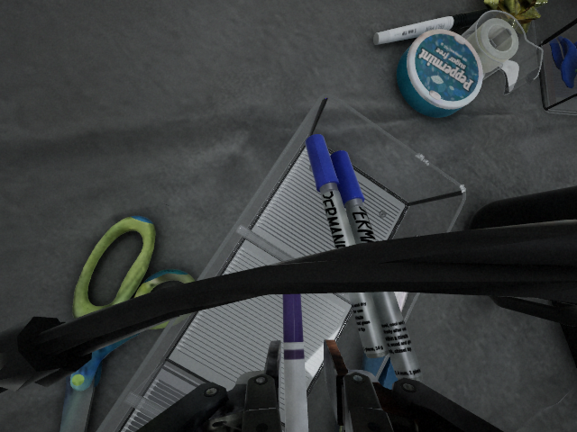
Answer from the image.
gripper advance to level with the round teal tin at x=430, y=80 (centimetres) = 6
EE-frame vertical error the round teal tin at x=430, y=80 (centimetres) = 21 up
TCP delta to the small tape roll at x=509, y=40 (centimetres) = 21 to the right, 26 up, 8 forward
claw alignment to the surface at x=498, y=362 (centimetres) = 19 to the right, 5 down
gripper centering move for the surface at x=433, y=141 (centimetres) = 13 to the right, 16 up
the round teal tin at x=430, y=80 left-right offset from the jaws (centimetres) = 12 to the right
claw tip to the surface at x=430, y=324 distance (centimetres) = 14
